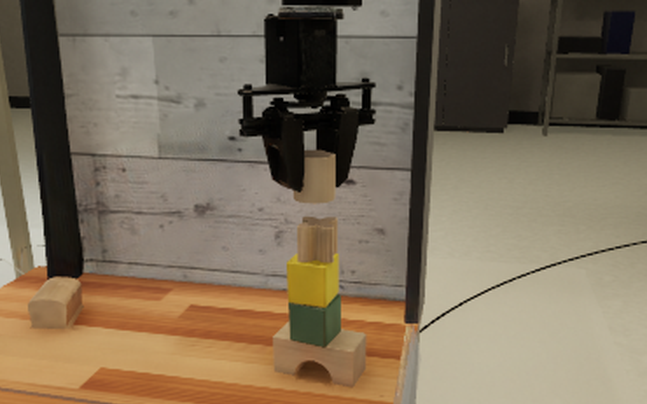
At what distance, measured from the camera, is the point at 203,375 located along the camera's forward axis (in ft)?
1.545

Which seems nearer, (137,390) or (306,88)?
(306,88)

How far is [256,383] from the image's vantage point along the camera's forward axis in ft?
1.507

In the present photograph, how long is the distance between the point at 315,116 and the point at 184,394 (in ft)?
0.682

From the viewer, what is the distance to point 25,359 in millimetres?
493

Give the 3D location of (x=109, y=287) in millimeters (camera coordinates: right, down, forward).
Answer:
(-204, 82, 627)

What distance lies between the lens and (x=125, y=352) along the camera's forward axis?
19.83 inches

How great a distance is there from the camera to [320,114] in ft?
1.425

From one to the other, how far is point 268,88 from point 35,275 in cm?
37.7

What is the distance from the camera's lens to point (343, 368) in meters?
0.452

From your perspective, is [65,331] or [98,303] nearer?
[65,331]

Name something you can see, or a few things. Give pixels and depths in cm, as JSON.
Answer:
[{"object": "wooden cylinder", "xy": [322, 189], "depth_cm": 43.2}, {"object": "yellow block", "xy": [317, 289], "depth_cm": 44.0}, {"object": "rounded long wooden block", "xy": [67, 296], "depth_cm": 54.9}, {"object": "green block", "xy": [319, 324], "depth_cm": 44.6}, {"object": "wooden arch block", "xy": [347, 368], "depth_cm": 45.1}]

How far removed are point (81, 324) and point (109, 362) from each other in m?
0.078

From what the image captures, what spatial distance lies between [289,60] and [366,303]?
10.03 inches

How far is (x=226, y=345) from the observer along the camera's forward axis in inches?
20.26

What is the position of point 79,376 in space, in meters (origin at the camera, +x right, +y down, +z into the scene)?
(-0.176, 0.126, 0.469)

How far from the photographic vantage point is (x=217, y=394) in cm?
44.6
